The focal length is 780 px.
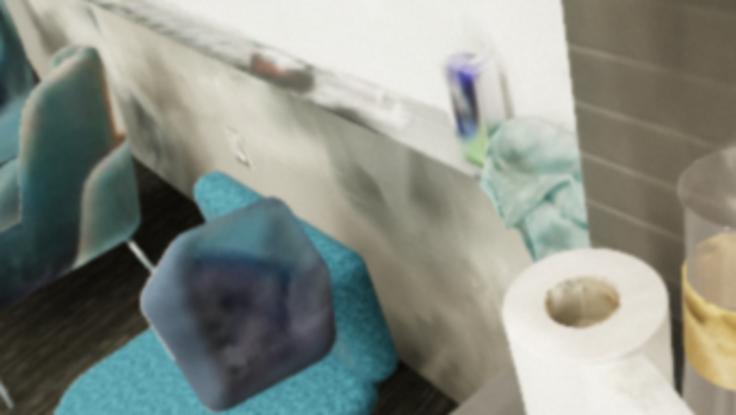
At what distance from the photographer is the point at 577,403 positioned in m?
0.404

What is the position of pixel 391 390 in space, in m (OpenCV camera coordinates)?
(0.059, 0.438, 1.839)

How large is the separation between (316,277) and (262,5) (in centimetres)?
57.1

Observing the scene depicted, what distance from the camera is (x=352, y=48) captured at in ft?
3.954

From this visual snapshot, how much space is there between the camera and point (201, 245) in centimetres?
92.2

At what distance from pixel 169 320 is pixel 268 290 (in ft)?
0.423

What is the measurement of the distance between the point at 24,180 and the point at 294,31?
3.123ft

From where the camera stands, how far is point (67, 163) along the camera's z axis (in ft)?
6.507

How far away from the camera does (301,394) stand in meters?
1.279

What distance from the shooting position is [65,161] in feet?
6.491

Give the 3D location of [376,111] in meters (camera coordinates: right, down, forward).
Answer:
(0.016, -0.142, 1.193)

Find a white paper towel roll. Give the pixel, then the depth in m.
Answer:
(594, 338), 0.394 m

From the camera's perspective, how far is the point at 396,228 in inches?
58.69

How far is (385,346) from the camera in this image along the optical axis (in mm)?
1252

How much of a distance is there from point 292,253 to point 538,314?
0.608 m
